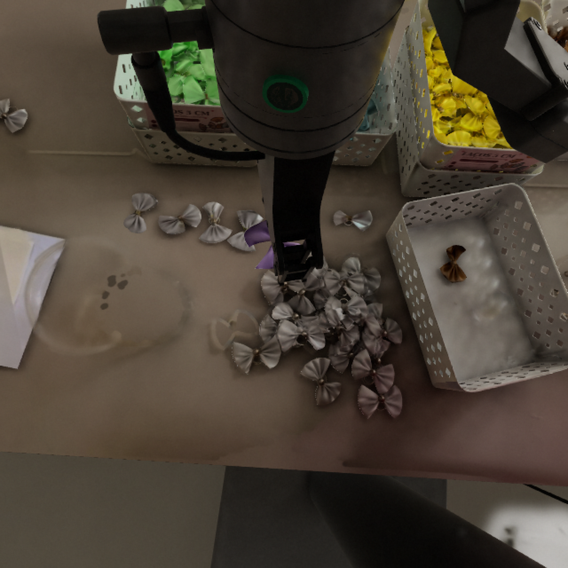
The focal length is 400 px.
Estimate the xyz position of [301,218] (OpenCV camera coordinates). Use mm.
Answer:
(9, -34, 208)

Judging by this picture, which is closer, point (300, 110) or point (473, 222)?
point (300, 110)

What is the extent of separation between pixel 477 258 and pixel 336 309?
176mm

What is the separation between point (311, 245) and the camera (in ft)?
0.748

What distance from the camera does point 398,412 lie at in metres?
0.390

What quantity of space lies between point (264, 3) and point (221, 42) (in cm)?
2.6

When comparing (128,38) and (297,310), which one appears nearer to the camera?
(128,38)

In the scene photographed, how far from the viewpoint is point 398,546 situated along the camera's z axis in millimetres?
374

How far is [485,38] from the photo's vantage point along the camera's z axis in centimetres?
12.1

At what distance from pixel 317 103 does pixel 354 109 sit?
0.059ft

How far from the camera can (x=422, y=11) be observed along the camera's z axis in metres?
0.426

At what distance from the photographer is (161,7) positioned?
11.5 cm

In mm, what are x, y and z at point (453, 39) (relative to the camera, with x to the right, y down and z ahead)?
(53, -76, 125)

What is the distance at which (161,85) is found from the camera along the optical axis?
0.442ft

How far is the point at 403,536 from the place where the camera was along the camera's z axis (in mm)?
381

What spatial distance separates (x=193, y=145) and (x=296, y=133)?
5.6cm

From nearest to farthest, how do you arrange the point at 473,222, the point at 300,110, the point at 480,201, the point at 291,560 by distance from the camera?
the point at 300,110, the point at 480,201, the point at 473,222, the point at 291,560
